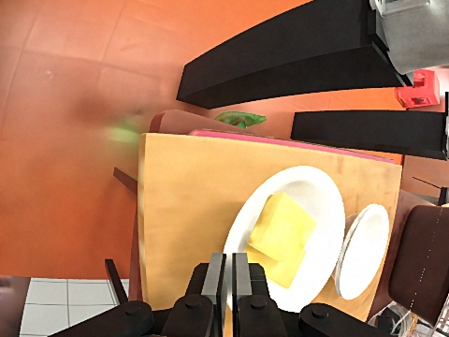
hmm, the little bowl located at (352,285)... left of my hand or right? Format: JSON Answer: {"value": "right"}
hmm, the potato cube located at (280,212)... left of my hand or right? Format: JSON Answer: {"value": "right"}
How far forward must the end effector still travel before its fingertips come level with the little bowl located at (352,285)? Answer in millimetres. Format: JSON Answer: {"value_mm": 104}
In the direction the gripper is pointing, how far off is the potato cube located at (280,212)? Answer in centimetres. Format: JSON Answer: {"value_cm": 2.2}
